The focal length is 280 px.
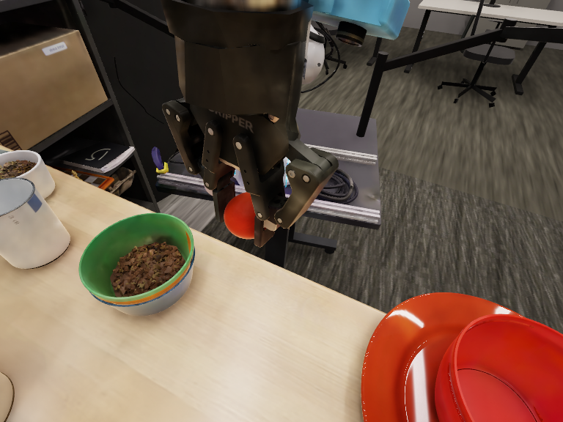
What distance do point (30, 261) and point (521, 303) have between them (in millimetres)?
1928

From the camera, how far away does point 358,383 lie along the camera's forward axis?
0.977 feet

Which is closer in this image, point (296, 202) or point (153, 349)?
point (296, 202)

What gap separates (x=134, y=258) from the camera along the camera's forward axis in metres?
0.365

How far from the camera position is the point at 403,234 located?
1.748 meters

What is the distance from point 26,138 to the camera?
0.946 metres

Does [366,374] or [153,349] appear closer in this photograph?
[366,374]

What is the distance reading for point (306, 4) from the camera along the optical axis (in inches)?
5.81

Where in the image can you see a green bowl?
(121, 239)

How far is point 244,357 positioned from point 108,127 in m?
1.462

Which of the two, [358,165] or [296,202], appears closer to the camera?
[296,202]

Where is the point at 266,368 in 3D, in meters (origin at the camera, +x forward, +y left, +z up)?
(0.303, 0.016, -0.168)

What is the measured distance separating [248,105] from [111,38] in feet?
4.468

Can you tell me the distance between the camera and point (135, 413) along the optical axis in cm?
27.0

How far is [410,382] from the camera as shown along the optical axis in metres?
0.295

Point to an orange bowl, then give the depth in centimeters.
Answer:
(174, 284), 31.2 centimeters

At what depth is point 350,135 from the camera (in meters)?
1.021

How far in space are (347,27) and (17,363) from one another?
0.433 m

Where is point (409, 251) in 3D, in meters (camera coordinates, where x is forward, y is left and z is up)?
(1.658, -0.745, -0.237)
